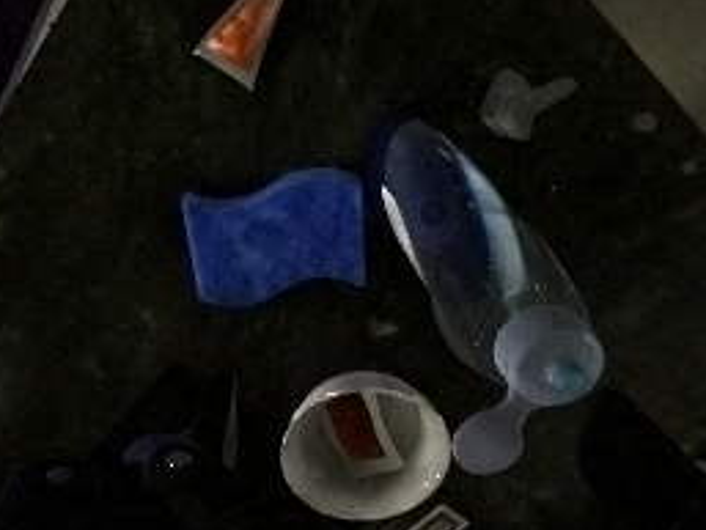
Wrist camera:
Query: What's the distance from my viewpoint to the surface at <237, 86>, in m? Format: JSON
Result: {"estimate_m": 0.397}
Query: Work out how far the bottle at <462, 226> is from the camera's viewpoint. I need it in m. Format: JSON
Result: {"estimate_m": 0.246}
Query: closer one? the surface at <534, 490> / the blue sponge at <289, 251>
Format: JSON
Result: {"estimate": "blue sponge at <289, 251>"}
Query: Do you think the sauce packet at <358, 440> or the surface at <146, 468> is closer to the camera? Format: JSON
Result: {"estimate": "surface at <146, 468>"}
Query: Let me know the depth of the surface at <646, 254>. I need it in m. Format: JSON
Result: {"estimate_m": 0.461}
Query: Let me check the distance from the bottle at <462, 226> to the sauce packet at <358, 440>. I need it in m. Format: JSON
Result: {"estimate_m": 0.287}
